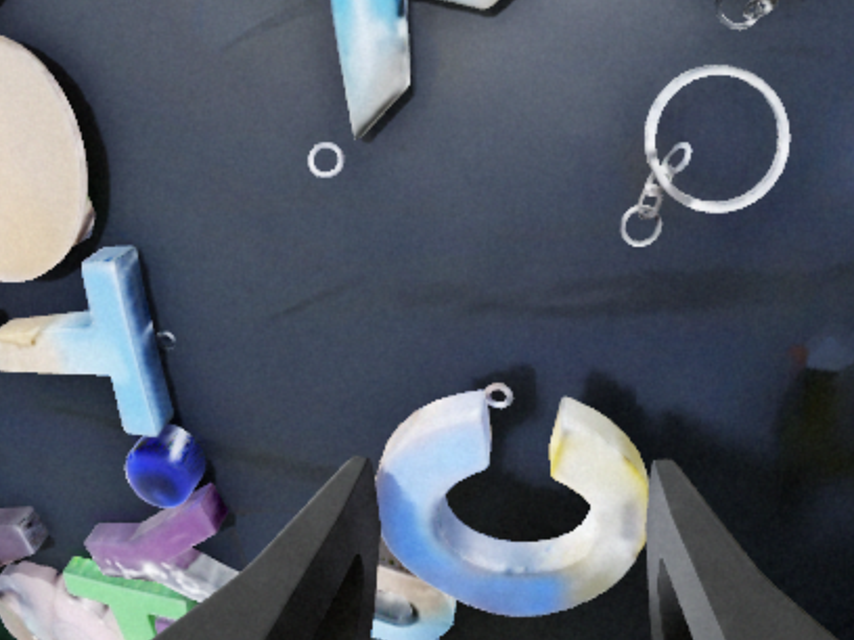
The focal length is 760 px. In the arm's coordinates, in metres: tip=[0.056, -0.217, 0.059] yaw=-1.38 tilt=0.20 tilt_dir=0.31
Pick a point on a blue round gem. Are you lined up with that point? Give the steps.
Blue round gem: at (149, 465)
Going straight down, the gripper lands at: (523, 358)
Offset right in the image ≈ -0.085 m
Offset up in the image ≈ -0.024 m
Image right, in the arm's axes = (cos(yaw), sin(yaw)) = (cos(-1.38), sin(-1.38)) = (0.190, -0.982)
Image up, in the arm's axes = (-sin(yaw), cos(yaw)) = (0.982, 0.190)
Move = offset right × image right + offset up × image up = -0.085 × (0.190, -0.982) + (-0.024) × (0.982, 0.190) = (-0.040, 0.079) m
New position = tip + move = (0.056, -0.217) + (-0.040, 0.079) = (0.016, -0.138) m
Distance to move = √((-0.040)² + 0.079²) = 0.089 m
Lined up (within 0.02 m)? 0.089 ≥ 0.02, so no
